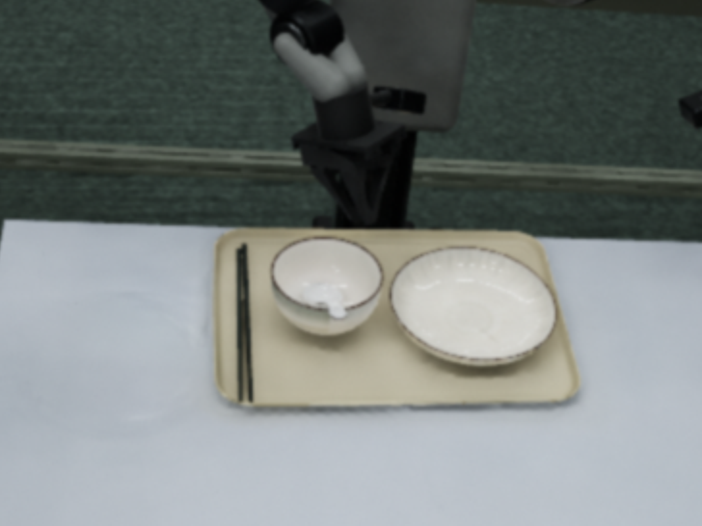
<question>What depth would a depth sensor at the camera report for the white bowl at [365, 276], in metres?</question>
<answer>1.49 m.</answer>
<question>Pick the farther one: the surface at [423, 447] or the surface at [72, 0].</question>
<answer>The surface at [72, 0].</answer>
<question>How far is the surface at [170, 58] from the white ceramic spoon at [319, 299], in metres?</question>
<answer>1.55 m.</answer>
